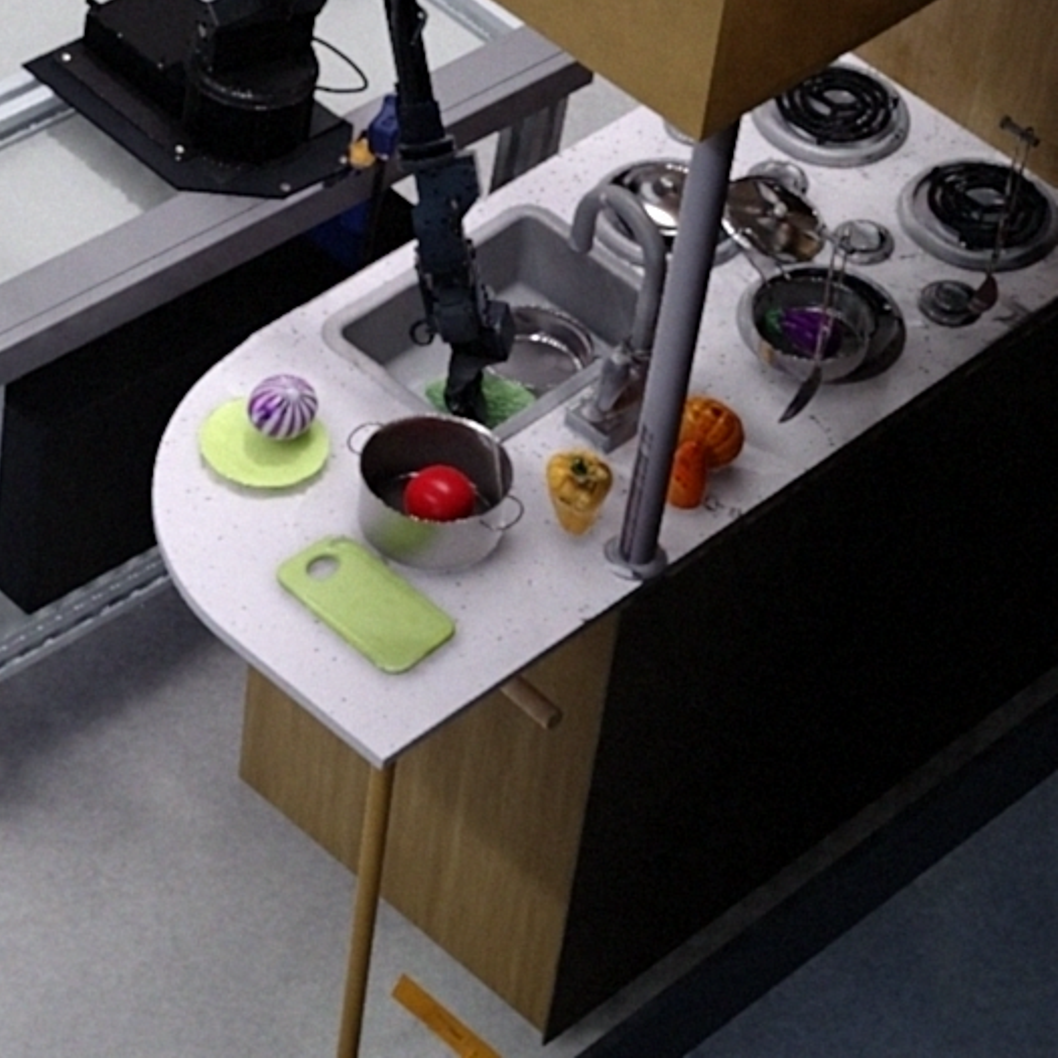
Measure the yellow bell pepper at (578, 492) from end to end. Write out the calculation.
Physical size ~ 6.5 cm
Edges: (578, 449), (578, 536)
Size in pixels = 536 - 449 = 87 px
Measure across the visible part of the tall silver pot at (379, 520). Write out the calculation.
Physical size ~ 11.6 cm
Edges: (356, 502), (513, 481)
Size in pixels = sqrt((513 - 356)**2 + (502 - 481)**2) = 158 px
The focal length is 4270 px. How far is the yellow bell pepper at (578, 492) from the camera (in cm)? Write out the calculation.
Distance = focal length * physical size / size in pixels = 4270 * 6.5 / 87 = 319.0 cm
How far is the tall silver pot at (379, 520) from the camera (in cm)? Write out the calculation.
Distance = focal length * physical size / size in pixels = 4270 * 11.6 / 158 = 313.5 cm
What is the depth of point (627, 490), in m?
3.088
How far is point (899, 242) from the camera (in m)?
3.411
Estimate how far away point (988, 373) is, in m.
3.348
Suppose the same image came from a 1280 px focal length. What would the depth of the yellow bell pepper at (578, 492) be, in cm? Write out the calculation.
Distance = focal length * physical size / size in pixels = 1280 * 6.5 / 87 = 95.6 cm
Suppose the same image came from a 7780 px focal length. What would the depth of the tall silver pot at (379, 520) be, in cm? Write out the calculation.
Distance = focal length * physical size / size in pixels = 7780 * 11.6 / 158 = 571.2 cm
